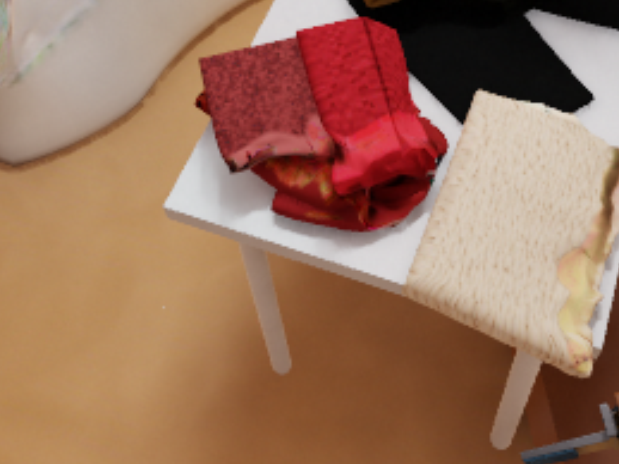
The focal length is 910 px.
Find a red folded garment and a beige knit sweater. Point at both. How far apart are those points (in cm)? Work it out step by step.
Red folded garment: at (326, 82), depth ≈ 122.9 cm
Beige knit sweater: at (541, 237), depth ≈ 115.2 cm
Gap across the image ≈ 33.4 cm
Depth gap = 122.9 - 115.2 = 7.7 cm
Distance = √(gap across the image² + depth gap²) = √(33.4² + 7.7²) = 34.3 cm
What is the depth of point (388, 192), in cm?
123.5
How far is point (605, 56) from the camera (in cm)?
136.8
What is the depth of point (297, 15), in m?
1.46
